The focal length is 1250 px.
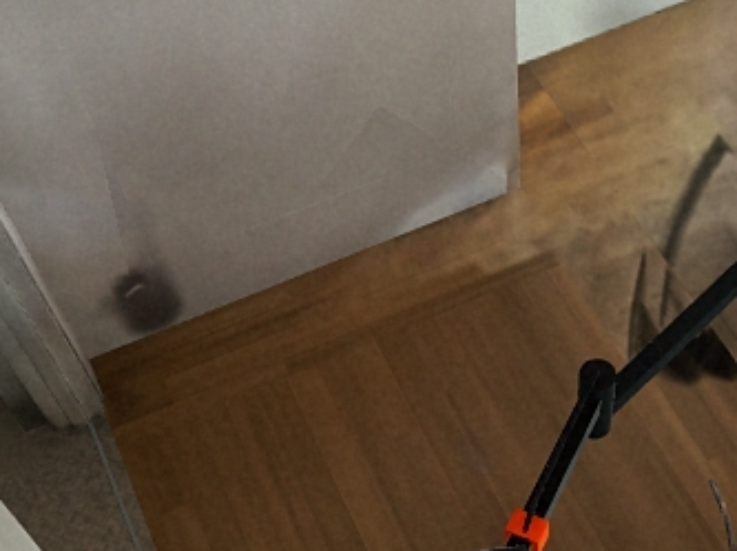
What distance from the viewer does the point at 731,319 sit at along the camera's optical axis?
2.179 m

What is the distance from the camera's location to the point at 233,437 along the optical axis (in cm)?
215.4

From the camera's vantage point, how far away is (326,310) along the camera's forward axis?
2291 mm

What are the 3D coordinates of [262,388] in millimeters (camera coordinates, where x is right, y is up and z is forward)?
(-184, -199, 2207)

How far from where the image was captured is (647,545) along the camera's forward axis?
6.369ft

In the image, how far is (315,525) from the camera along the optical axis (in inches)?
80.07

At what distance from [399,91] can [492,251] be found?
0.380 meters

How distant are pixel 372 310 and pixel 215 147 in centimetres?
43.3

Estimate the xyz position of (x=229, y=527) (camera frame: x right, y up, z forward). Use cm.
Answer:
(-22.8, -41.4, 205.0)

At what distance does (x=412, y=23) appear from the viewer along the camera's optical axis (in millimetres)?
2013

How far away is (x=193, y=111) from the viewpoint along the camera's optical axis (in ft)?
6.464

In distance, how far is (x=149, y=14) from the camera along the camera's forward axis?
5.954 ft

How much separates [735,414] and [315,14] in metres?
0.939

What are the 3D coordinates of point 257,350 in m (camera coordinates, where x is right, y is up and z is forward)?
(-0.195, -0.136, 2.256)

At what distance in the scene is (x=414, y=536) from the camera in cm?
200.0
